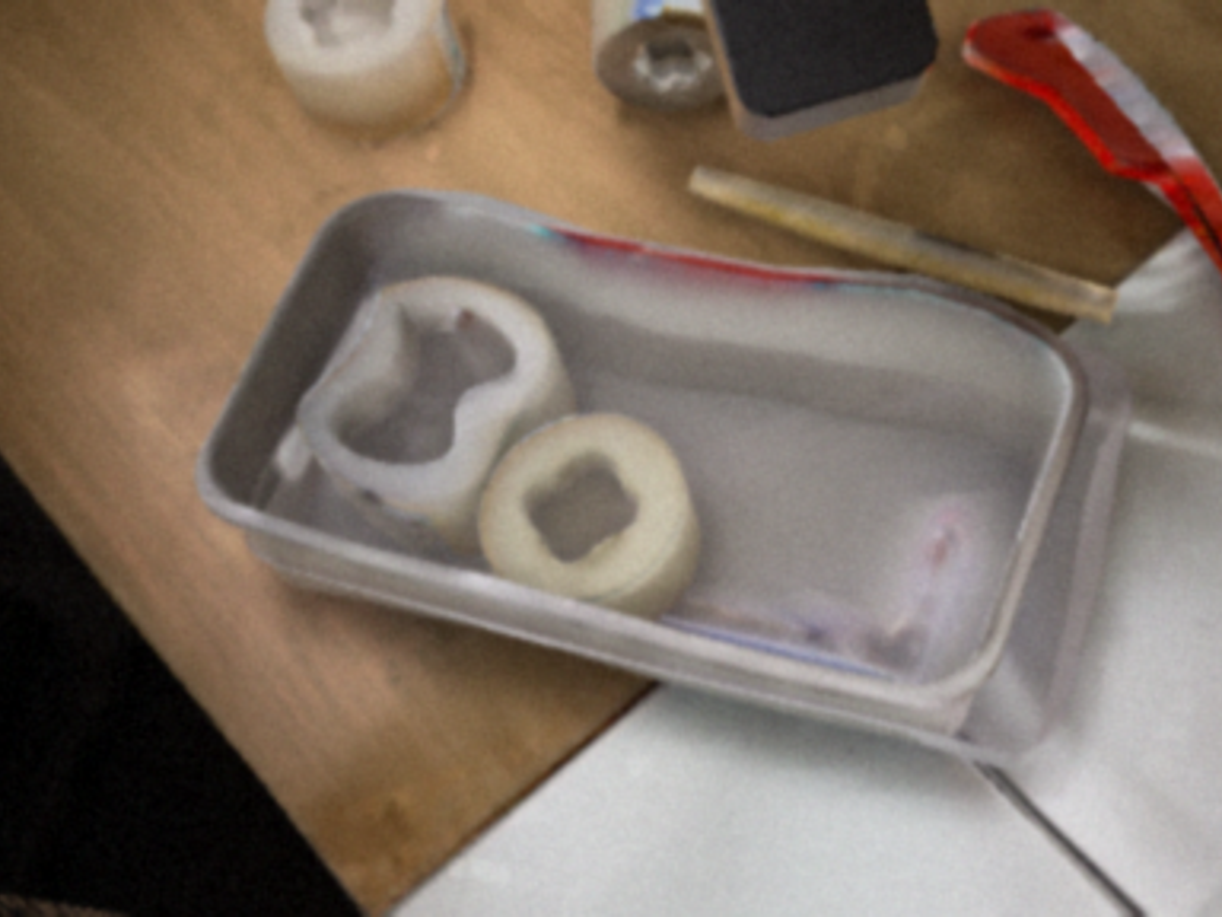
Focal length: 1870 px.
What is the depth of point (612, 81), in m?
0.680
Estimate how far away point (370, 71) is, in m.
0.677
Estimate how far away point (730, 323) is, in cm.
59.6
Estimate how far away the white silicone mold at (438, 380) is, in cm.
62.3
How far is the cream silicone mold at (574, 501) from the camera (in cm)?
60.4
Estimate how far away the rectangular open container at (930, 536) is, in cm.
58.4
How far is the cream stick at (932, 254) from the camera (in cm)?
65.7
